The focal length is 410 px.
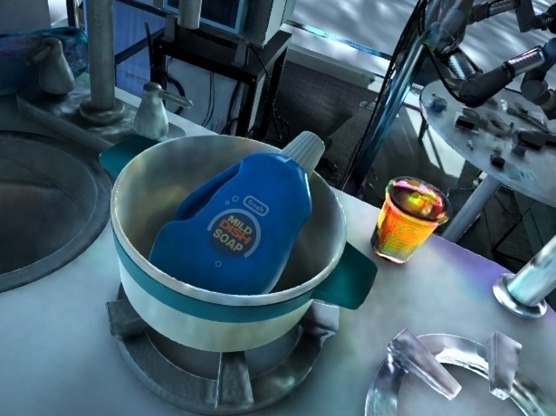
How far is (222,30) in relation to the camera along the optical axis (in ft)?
5.03

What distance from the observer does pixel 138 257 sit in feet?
0.57

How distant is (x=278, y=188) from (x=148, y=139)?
8.8cm

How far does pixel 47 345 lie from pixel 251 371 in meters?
0.11

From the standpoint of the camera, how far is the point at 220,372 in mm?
210

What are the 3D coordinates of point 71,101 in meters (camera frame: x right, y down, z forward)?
(-0.185, -0.096, 0.365)

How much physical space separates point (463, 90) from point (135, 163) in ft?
4.34

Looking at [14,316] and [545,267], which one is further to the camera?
[545,267]

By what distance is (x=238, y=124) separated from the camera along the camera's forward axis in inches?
67.24

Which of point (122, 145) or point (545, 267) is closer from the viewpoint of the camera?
point (122, 145)

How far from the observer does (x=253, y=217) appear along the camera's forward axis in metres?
0.21

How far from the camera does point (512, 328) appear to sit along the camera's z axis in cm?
31.4

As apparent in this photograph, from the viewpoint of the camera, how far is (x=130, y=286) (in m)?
0.20

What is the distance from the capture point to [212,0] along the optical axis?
140.9 cm

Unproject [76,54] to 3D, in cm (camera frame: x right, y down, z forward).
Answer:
(-18.8, -14.3, 38.0)

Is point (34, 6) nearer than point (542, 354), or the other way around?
point (542, 354)

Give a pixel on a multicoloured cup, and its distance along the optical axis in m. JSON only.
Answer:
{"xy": [404, 219], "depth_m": 0.301}

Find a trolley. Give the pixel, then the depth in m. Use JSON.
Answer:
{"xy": [239, 33], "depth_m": 1.524}

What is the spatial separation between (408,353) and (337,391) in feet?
0.16
